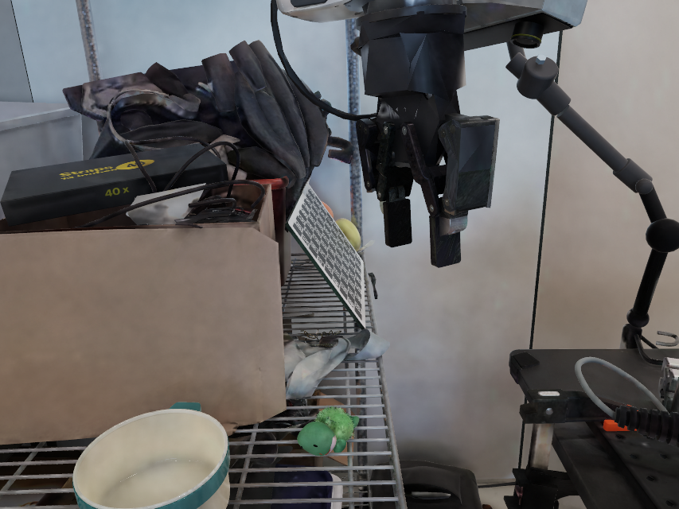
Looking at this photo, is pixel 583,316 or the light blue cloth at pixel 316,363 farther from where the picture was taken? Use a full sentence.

From the camera's viewpoint, the farther of pixel 583,316 and the light blue cloth at pixel 316,363 is pixel 583,316.

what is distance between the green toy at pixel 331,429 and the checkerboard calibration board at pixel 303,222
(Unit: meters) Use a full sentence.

The segment joining the green toy at pixel 331,429 and the checkerboard calibration board at pixel 303,222 has a length of 0.362 m.

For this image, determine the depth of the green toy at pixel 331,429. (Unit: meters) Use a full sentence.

The green toy at pixel 331,429 appears at a camera distance of 0.525 m.

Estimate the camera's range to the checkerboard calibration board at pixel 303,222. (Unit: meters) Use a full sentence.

The distance from the camera to the checkerboard calibration board at pixel 303,222 comes out to 0.801 m.

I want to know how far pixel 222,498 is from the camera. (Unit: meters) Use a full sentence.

Along the camera's viewing axis, pixel 222,498 is 0.437 m out.

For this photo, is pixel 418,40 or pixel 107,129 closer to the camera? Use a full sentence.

When pixel 418,40 and pixel 107,129 are compared by distance to the camera, the closer is pixel 418,40.

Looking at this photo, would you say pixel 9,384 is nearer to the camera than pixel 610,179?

Yes.

